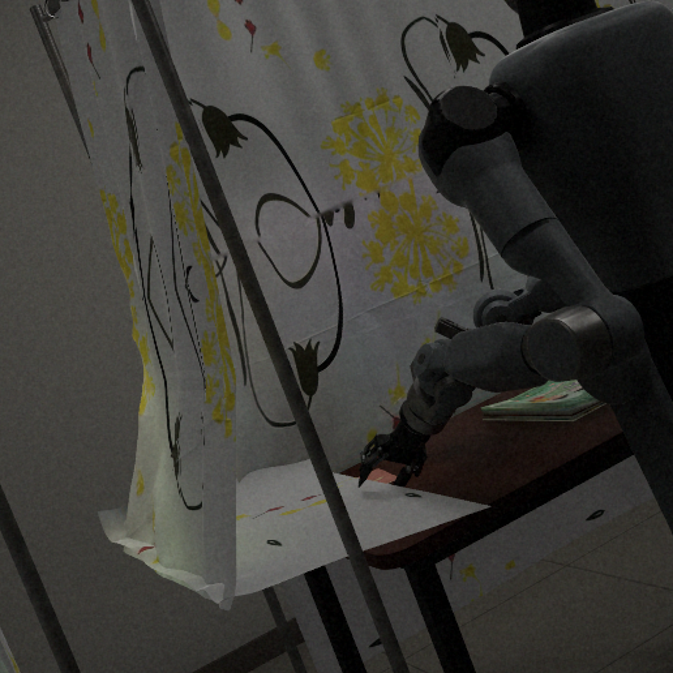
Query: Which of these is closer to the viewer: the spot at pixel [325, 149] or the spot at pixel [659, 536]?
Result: spot at pixel [325, 149]
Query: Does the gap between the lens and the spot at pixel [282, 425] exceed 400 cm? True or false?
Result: false
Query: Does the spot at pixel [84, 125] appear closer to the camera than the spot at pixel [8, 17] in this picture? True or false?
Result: true
